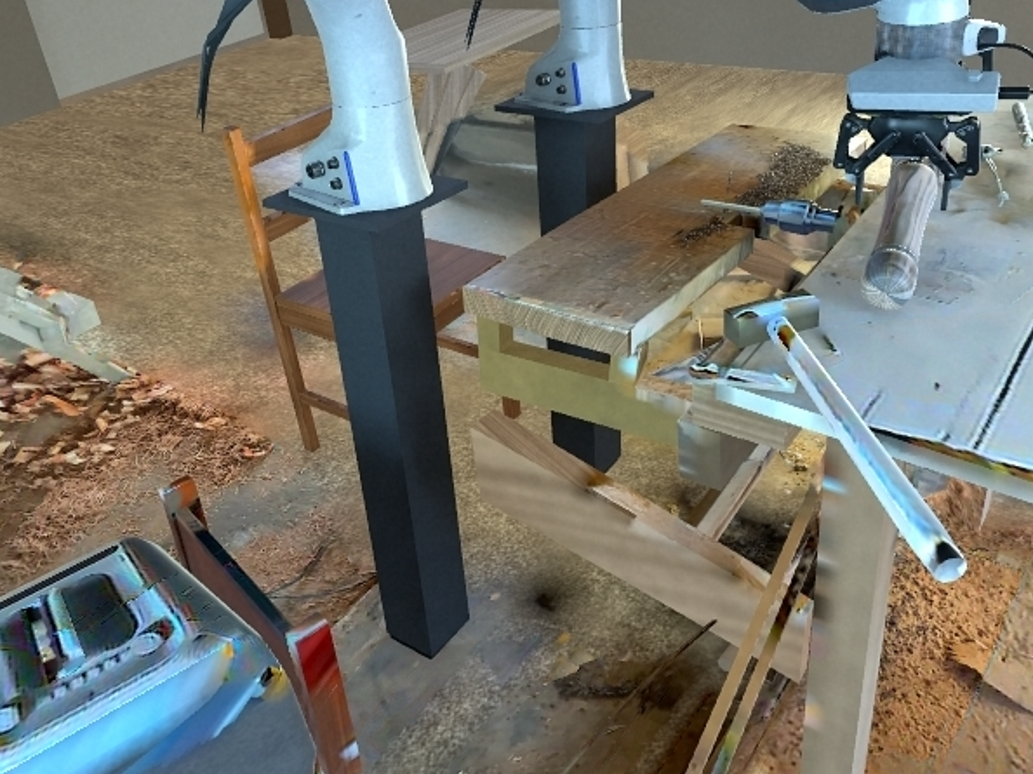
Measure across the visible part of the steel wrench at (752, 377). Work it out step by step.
Physical span ≈ 10.8 cm
Edges: (688, 371), (796, 382)
Span in the image = √((796 - 688)² + (382 - 371)²) = 109 px
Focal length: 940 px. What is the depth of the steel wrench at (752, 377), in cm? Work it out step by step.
Depth = focal length · physical span / span in the image = 940 · 10.8 / 109 = 93.1 cm
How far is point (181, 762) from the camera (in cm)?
101.6
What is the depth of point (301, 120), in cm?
209.6
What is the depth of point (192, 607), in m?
1.075
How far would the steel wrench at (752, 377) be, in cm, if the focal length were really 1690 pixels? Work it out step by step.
Depth = focal length · physical span / span in the image = 1690 · 10.8 / 109 = 167.4 cm
